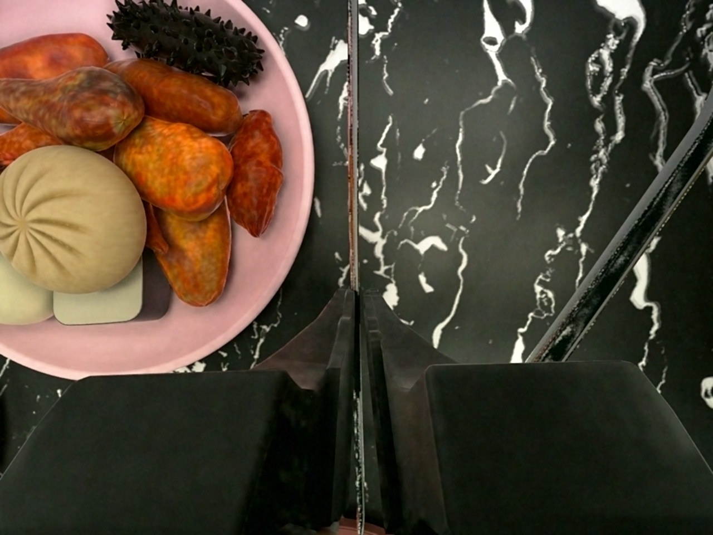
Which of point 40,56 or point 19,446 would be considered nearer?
point 40,56

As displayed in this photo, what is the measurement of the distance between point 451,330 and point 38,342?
0.206 meters

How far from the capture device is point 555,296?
0.203m

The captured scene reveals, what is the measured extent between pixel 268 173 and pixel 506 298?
5.31 inches

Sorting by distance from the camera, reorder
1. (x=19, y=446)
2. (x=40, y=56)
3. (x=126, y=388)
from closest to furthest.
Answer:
(x=126, y=388)
(x=40, y=56)
(x=19, y=446)

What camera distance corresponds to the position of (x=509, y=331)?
204mm

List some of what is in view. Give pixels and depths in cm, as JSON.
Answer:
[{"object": "reddish-brown teardrop-shaped food", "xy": [89, 97], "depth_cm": 15.0}, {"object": "beige round bun", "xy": [61, 191], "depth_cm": 13.9}]

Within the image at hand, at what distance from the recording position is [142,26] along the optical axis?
0.173 metres

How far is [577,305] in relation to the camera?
0.144 metres

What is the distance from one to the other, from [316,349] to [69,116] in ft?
0.454

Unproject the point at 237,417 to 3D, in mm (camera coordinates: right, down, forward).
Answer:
(-10, 12, 32)

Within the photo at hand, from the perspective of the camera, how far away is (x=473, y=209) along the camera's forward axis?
0.202 metres

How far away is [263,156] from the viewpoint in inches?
6.94

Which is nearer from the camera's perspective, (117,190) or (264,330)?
(117,190)

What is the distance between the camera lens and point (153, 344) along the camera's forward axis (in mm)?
194

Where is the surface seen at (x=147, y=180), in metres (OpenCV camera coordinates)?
(-0.088, -0.037, 0.165)

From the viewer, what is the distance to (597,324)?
0.665 feet

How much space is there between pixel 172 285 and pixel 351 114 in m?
0.117
